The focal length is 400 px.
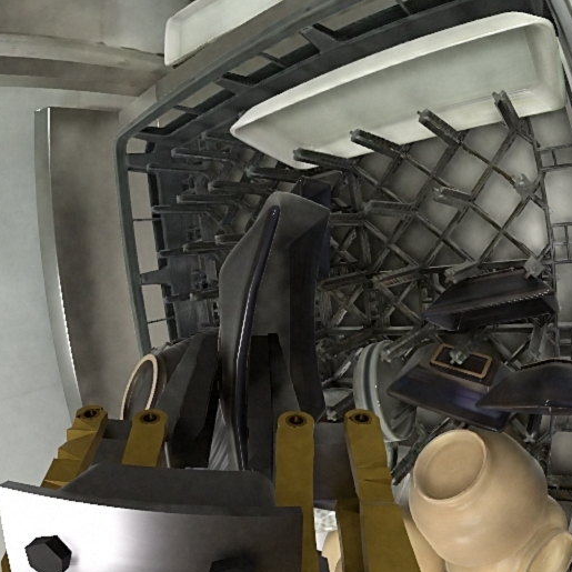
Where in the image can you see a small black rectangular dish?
[484,300]

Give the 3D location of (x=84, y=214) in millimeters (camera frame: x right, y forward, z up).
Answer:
(-310, 556, 113)

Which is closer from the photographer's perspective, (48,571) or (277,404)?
(48,571)

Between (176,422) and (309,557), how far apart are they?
0.201 ft

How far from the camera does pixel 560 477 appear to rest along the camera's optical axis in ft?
0.863

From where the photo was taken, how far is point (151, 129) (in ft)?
1.460

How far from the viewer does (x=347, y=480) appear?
0.105 meters

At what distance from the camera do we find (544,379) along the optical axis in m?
0.163

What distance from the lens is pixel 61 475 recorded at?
0.074m

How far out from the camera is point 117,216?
0.600 m

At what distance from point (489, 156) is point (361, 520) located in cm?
30.9

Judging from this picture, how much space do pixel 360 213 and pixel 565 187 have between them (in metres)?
0.182

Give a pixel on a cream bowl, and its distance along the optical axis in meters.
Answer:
(455, 485), 0.210 meters

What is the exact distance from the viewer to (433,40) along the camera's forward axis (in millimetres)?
196

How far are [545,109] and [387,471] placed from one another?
28.2cm

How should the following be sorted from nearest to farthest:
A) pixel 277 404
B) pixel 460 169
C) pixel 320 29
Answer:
pixel 277 404 → pixel 320 29 → pixel 460 169

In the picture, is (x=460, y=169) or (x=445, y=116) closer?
(x=445, y=116)

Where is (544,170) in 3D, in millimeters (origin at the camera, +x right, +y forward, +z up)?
(196, 249, 88)

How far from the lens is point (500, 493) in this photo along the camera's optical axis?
0.624ft
